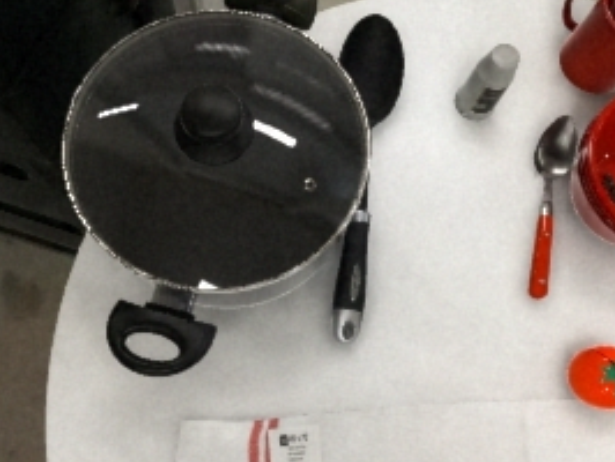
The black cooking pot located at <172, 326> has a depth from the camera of 0.344 metres.
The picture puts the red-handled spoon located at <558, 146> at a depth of 0.546 metres.
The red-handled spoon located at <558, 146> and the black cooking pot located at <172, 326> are 0.442 metres apart.
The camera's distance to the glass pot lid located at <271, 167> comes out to 0.375 metres.
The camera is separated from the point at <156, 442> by 0.407 metres.
